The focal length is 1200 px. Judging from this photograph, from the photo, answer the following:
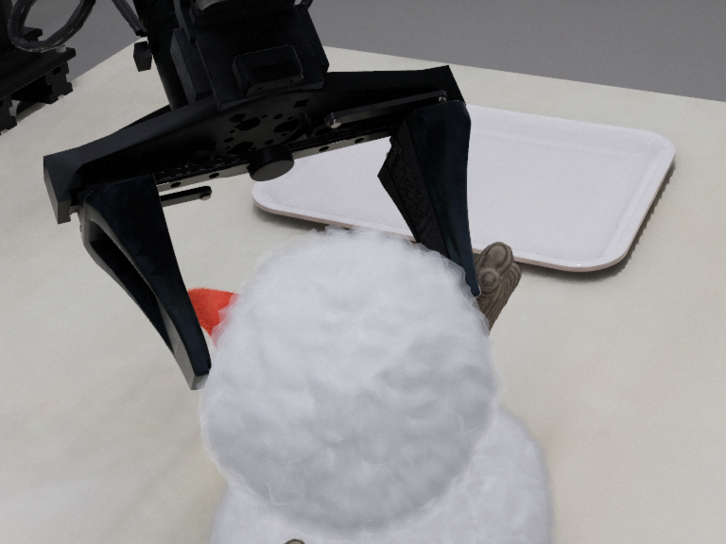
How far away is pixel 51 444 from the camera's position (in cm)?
63.5

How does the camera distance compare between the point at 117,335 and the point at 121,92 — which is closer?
the point at 117,335

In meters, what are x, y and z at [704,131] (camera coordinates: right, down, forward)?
(0.258, -0.106, 0.904)

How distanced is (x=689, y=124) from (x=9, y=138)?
0.53 meters

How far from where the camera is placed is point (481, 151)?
88.5cm

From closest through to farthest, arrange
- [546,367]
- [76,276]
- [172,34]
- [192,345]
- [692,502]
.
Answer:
[192,345] < [172,34] < [692,502] < [546,367] < [76,276]

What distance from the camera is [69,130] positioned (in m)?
0.96

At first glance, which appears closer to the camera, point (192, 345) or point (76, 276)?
point (192, 345)

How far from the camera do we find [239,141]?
460mm

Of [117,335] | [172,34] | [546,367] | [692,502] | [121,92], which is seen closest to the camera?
[172,34]

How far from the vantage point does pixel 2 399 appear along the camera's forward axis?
2.198 feet

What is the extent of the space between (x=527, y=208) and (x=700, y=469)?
26.6 cm

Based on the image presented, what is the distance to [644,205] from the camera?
31.08 inches

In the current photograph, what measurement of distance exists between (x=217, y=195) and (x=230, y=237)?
2.45 inches

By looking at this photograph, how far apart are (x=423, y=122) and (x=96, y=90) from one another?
2.102 feet

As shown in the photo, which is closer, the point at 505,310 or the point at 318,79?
the point at 318,79

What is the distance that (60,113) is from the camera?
0.99 metres

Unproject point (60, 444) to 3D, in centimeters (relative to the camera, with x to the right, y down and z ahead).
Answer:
(-16.1, 9.2, 63.4)

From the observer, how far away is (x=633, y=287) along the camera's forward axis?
2.403 feet

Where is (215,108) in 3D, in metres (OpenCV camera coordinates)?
(-0.053, -0.059, 0.428)

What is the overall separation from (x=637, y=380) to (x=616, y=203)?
7.51 inches

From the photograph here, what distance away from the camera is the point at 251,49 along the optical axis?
433 millimetres

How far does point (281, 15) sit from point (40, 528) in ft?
0.95
